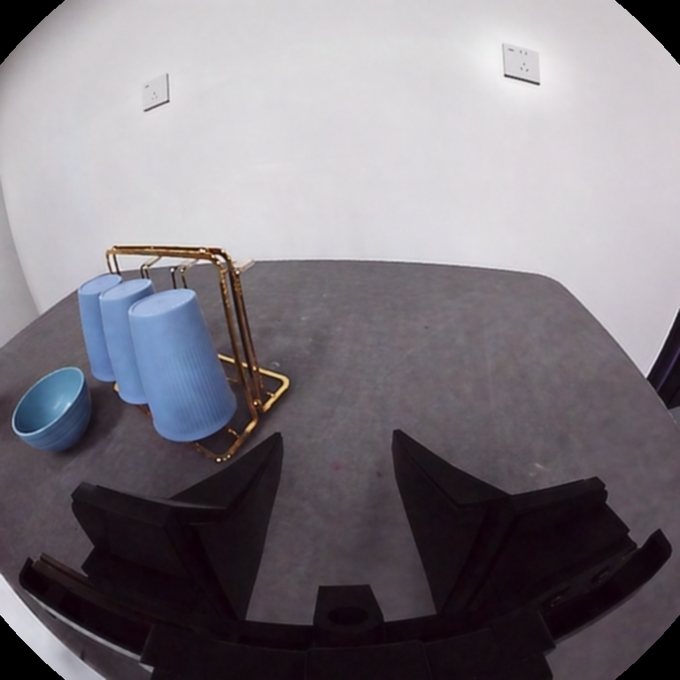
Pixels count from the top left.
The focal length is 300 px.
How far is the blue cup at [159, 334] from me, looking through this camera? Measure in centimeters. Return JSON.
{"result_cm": 18.5}
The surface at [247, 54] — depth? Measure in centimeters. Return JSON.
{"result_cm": 43.6}
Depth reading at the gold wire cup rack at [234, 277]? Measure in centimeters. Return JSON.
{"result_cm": 21.8}
